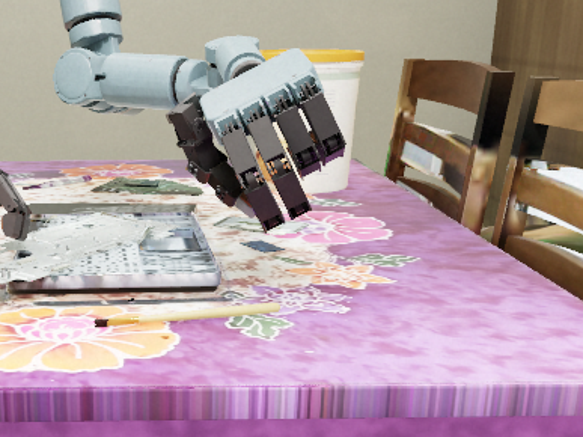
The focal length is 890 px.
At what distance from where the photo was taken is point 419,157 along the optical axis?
63.98 inches

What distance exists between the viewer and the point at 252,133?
799 mm

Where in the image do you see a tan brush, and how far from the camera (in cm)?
[249,308], 85.4 cm

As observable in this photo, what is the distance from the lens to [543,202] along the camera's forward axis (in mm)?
1164

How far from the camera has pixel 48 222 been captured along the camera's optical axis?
3.698ft

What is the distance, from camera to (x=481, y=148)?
4.321 feet

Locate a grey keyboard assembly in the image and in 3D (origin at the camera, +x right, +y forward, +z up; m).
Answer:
(131,270), at (-0.167, 0.909, -0.054)

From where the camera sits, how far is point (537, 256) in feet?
3.821

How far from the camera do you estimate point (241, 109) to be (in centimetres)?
81.5

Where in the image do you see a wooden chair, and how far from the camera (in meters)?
(448,85), 1.545 meters
